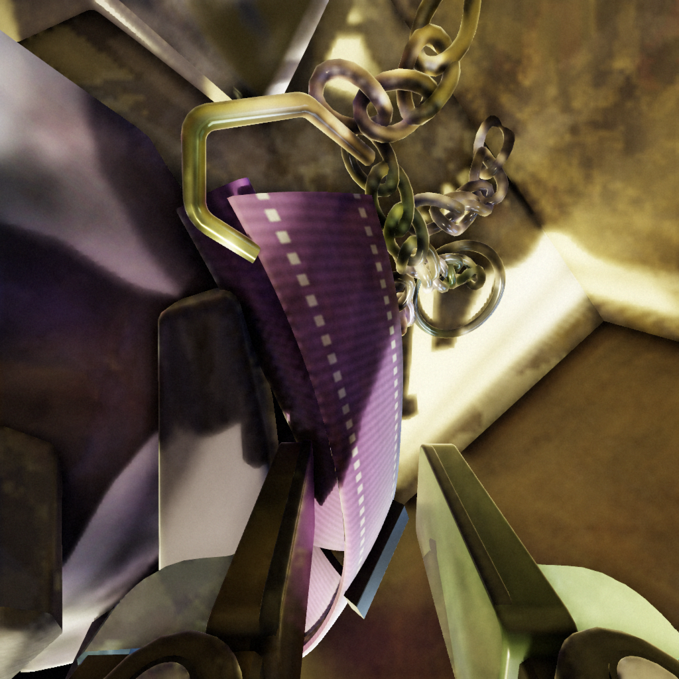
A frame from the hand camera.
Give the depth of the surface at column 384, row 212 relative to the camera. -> 9 centimeters
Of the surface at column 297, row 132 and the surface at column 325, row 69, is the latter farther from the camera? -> Nope
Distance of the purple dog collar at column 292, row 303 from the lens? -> 5 centimeters
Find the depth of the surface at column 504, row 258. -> 10 centimeters
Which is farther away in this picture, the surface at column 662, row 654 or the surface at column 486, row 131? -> The surface at column 486, row 131
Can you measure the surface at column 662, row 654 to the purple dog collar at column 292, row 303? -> 5 centimeters
